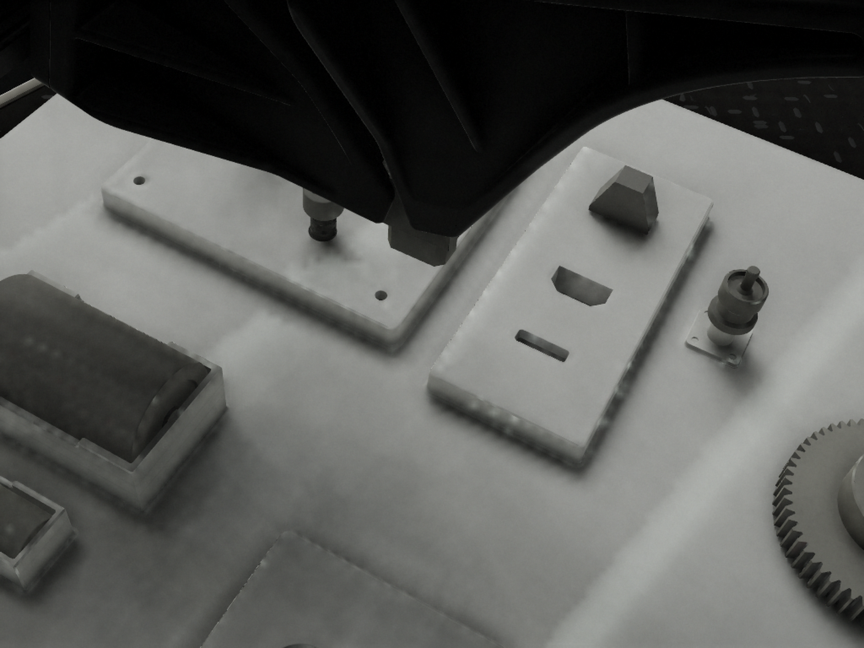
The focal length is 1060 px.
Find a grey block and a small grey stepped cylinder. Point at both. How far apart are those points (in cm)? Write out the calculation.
Grey block: at (623, 200), depth ≈ 34.5 cm
Small grey stepped cylinder: at (747, 298), depth ≈ 31.5 cm
Gap across the image ≈ 4.5 cm
Depth gap = 34.5 - 31.5 = 3.0 cm
Distance = √(gap across the image² + depth gap²) = √(4.5² + 3.0²) = 5.4 cm
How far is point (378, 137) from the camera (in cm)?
21.9
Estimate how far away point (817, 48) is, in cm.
14.5
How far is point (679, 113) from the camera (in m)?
0.40
